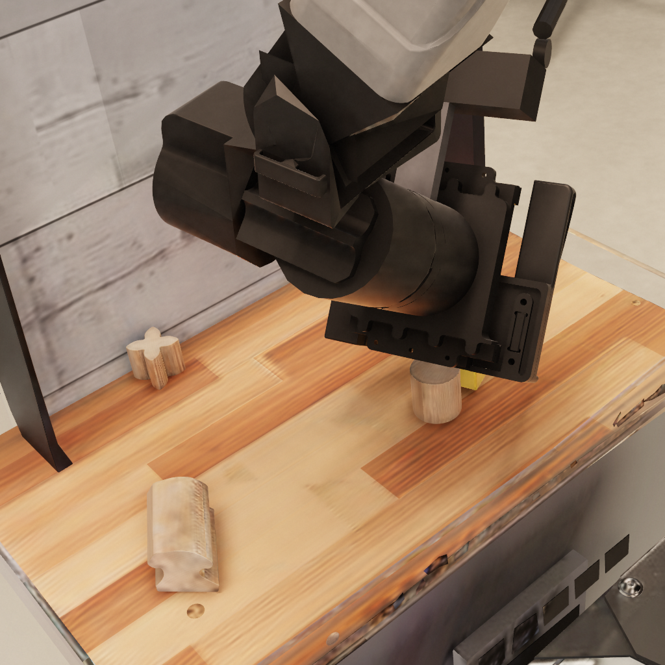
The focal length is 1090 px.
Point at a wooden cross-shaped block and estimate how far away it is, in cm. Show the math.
Location: (148, 362)
Edge pixels: (142, 339), (170, 375)
Span in pixels = √((170 - 142)² + (375 - 339)²) = 46 px
Actual span ≈ 2.9 cm
Depth = focal length · actual span / span in pixels = 1090 · 2.9 / 46 = 68.7 cm
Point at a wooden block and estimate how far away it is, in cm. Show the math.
Location: (188, 549)
Edge pixels: (176, 477), (184, 591)
Span in pixels = √((184 - 176)² + (591 - 477)²) = 114 px
Actual span ≈ 5.8 cm
Depth = focal length · actual span / span in pixels = 1090 · 5.8 / 114 = 55.5 cm
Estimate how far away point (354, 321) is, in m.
0.57
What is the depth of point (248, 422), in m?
0.64
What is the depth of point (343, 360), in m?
0.67
